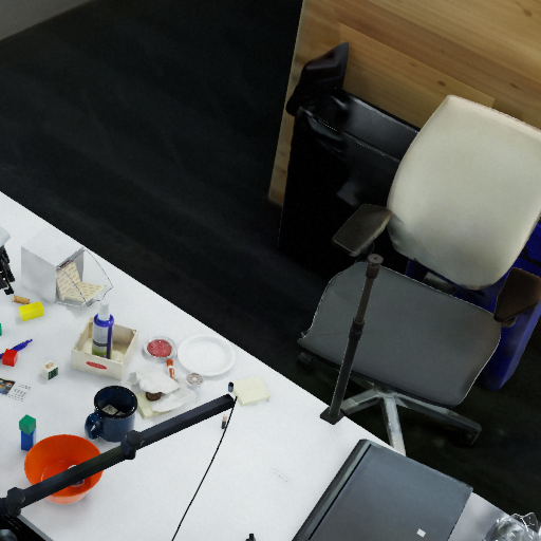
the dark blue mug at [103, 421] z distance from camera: 266 centimeters.
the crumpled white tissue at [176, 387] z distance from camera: 283 centimeters.
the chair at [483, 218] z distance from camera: 354 centimeters.
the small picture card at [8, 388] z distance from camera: 279 centimeters.
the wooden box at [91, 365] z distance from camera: 285 centimeters.
